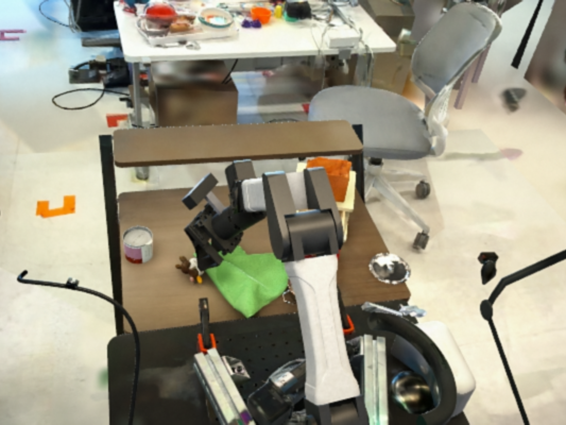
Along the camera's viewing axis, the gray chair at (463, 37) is 7 feet out.
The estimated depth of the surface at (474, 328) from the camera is 7 feet.
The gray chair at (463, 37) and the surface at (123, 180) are 5 feet apart.
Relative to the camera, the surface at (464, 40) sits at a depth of 7 feet.
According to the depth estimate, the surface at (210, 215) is 4 feet from the camera.
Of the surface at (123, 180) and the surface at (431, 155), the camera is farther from the surface at (123, 180).
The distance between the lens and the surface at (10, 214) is 8 feet.
